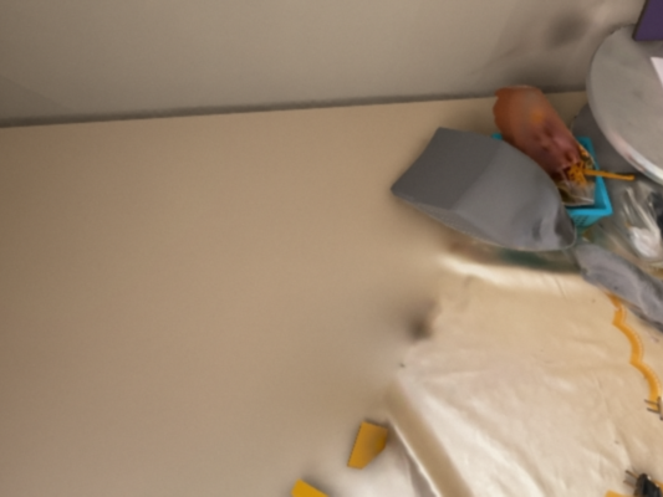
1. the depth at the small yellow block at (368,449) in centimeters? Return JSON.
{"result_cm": 95.4}
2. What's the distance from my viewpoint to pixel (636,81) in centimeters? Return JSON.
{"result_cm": 115.9}
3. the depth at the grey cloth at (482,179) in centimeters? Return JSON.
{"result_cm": 107.1}
